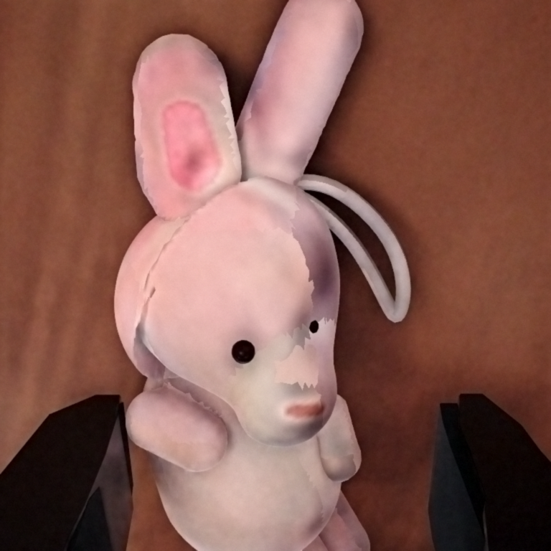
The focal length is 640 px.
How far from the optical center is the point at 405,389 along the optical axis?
0.431 feet

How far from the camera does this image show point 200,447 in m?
0.096

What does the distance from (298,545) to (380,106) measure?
75 millimetres

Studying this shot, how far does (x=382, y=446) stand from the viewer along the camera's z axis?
139 millimetres

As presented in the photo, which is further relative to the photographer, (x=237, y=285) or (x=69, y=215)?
(x=69, y=215)

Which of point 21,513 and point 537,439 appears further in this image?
point 537,439

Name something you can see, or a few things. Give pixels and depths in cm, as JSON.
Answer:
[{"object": "pink plush rabbit", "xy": [214, 453], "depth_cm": 9.7}]

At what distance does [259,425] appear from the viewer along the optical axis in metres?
0.086

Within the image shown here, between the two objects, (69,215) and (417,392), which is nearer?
(69,215)

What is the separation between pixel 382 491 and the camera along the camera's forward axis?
14.6cm

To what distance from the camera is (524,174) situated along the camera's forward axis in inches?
4.29

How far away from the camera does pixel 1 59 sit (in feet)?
0.312

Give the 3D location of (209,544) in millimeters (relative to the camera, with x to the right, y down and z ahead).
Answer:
(-11, 45, 108)

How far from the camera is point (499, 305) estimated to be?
0.122 metres

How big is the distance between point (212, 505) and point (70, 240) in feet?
0.166

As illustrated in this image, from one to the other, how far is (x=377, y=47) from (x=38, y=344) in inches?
3.16

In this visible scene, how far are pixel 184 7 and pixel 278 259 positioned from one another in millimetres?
40

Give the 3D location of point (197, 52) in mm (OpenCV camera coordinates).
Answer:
(-10, -30, 84)
